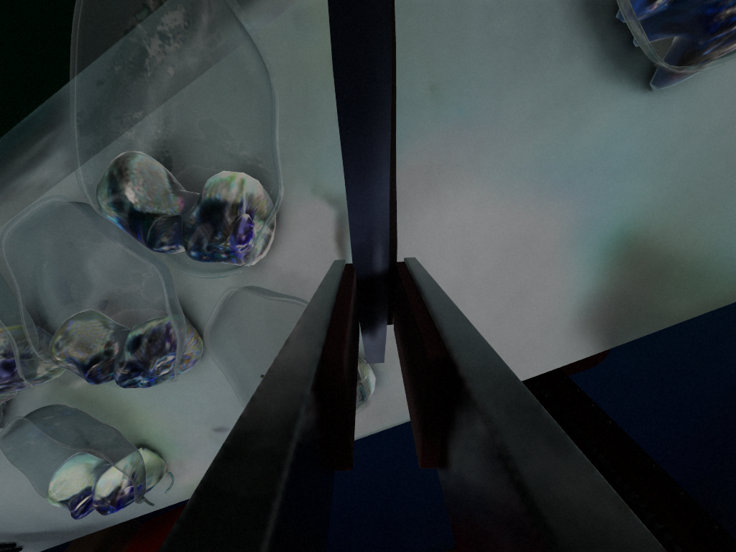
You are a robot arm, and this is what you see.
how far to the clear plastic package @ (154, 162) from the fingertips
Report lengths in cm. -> roughly 16.4 centimeters
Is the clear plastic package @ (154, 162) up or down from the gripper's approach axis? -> up
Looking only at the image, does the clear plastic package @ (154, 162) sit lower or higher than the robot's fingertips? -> higher
